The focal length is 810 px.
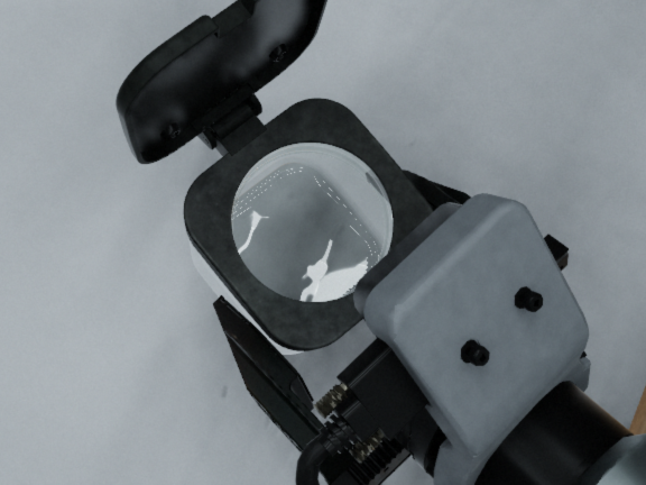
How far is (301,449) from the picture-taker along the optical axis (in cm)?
26.5

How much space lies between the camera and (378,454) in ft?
0.895

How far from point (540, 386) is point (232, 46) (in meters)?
0.130

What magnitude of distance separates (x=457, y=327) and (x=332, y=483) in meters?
0.101

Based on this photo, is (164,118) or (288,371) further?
(288,371)

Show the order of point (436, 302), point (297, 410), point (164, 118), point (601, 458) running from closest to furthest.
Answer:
point (436, 302) < point (601, 458) < point (164, 118) < point (297, 410)

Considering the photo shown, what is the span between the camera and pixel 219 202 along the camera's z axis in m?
0.279

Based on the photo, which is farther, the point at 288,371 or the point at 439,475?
the point at 288,371

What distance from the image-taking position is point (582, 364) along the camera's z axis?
10.11 inches

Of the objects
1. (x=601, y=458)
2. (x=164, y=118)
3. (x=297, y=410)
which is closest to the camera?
(x=601, y=458)

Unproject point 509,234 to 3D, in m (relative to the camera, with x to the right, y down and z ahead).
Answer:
(0.046, -0.002, 0.199)

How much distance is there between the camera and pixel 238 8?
21.2cm

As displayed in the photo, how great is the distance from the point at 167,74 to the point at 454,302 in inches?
3.84

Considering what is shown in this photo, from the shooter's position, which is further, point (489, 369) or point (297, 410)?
point (297, 410)

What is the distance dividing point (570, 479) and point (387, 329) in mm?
78

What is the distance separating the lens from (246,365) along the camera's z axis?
284 mm

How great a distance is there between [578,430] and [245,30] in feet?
0.491

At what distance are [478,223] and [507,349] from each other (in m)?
0.035

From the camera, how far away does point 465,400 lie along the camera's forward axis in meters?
0.204

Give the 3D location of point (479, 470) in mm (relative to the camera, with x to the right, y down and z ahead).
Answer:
(46, 67, 237)

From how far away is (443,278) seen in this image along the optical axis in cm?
19.2

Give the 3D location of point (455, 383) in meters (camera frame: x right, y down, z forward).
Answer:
(0.033, 0.035, 0.201)

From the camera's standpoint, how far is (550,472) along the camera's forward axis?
227 mm
